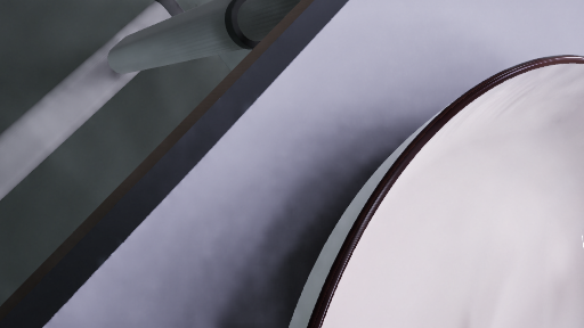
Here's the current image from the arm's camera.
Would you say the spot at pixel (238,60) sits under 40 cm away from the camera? no
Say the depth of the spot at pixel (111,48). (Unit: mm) 698 mm
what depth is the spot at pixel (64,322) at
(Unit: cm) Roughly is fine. 9 cm
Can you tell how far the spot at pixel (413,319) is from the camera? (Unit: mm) 133 mm
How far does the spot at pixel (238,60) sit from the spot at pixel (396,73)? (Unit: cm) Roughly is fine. 42 cm
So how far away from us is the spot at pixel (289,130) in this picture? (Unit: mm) 114 mm
